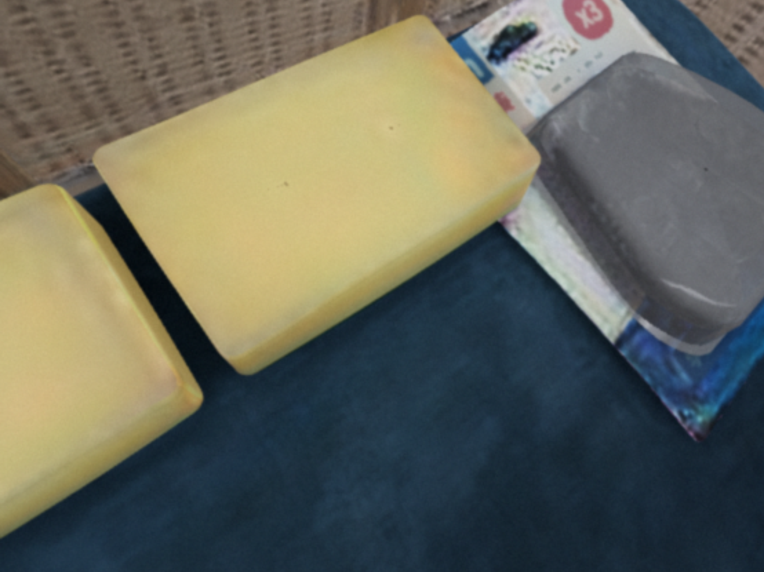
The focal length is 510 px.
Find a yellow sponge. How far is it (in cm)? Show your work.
Pixel: (364, 155)
Edge pixels: (164, 272), (474, 73)
Size in the image = √((474 − 164)² + (272 − 73)²) = 368 px
Real size ≈ 10.6 cm
Distance = focal length × real size ÷ size in the image = 510 × 10.6 ÷ 368 = 14.7 cm
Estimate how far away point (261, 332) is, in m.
0.126
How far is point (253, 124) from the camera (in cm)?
14.1
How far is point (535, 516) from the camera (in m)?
0.159
